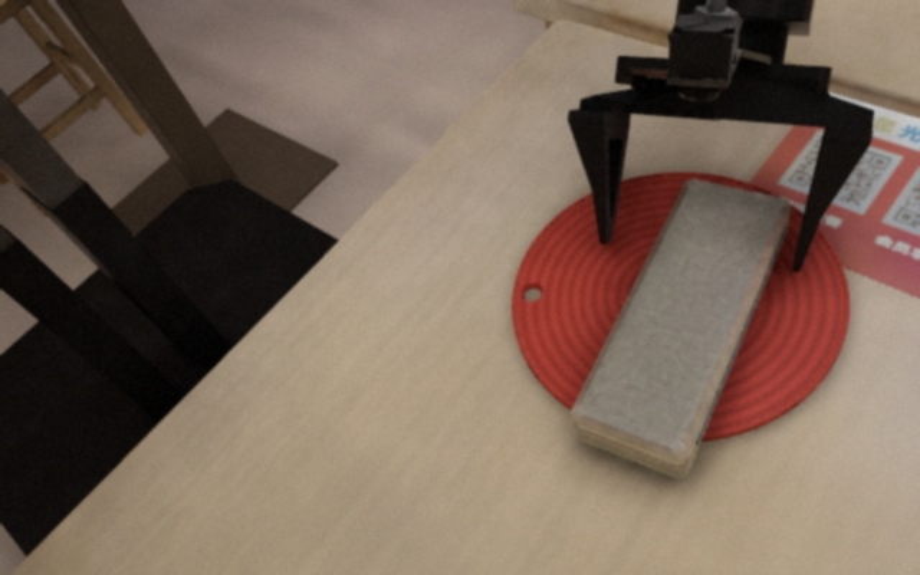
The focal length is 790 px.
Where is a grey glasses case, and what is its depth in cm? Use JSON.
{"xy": [683, 296], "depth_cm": 40.1}
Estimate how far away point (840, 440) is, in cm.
37.0
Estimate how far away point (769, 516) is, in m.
0.36
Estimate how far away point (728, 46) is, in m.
0.32
